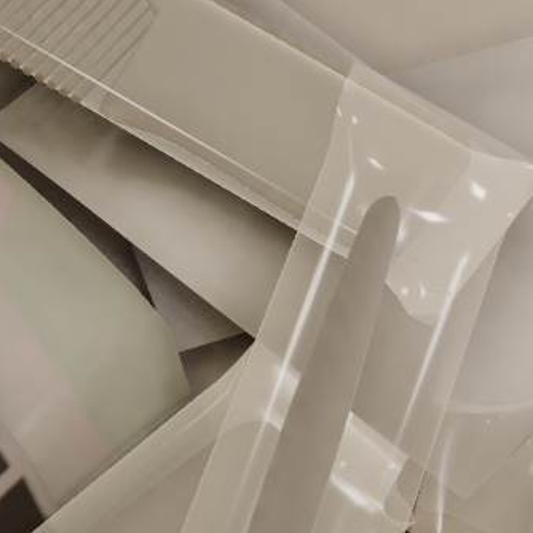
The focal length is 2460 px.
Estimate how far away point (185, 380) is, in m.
0.348
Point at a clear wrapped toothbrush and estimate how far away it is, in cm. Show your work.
Position in the image: (367, 410)
Edges: (262, 323), (451, 393)
Apparent span = √((451 - 262)² + (393 - 323)²) = 202 px
Physical span ≈ 2.7 cm
Depth = focal length · physical span / apparent span = 2460 · 2.7 / 202 = 32.9 cm
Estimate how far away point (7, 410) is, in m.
0.327
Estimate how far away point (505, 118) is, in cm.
37.8
